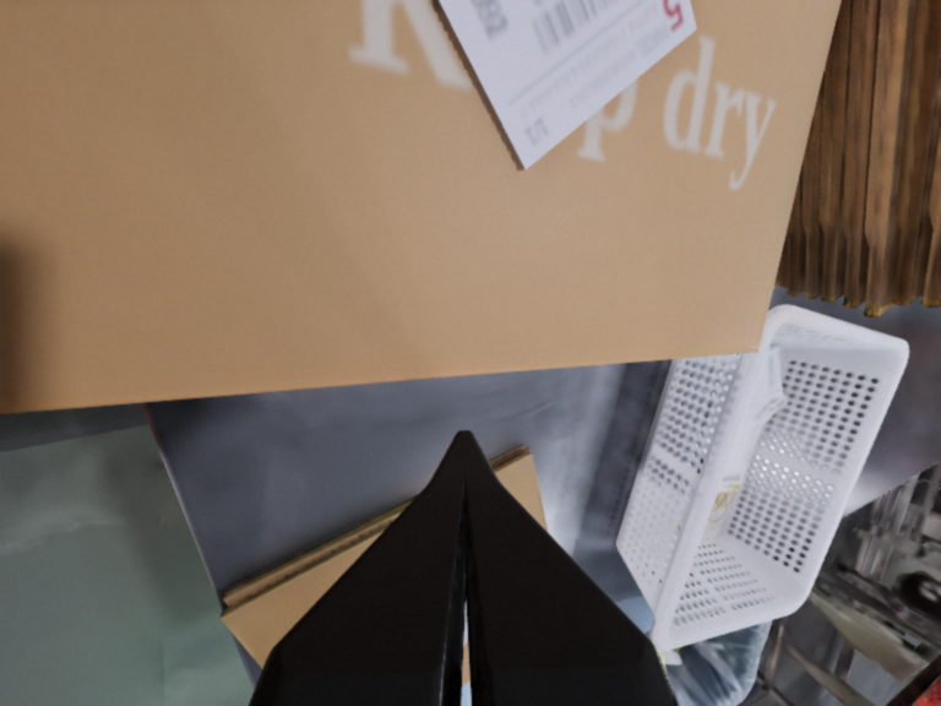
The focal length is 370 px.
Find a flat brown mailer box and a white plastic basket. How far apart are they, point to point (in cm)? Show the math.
Flat brown mailer box: pixel (355, 536), depth ≈ 34.6 cm
White plastic basket: pixel (827, 342), depth ≈ 45.8 cm
Difference across the image ≈ 58.2 cm
Depth difference = 45.8 - 34.6 = 11.2 cm
Straight-line distance = √(difference across the image² + depth difference²) = √(58.2² + 11.2²) = 59.3 cm
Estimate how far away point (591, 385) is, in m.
0.43
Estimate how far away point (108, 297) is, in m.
0.08
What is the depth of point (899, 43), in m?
0.17
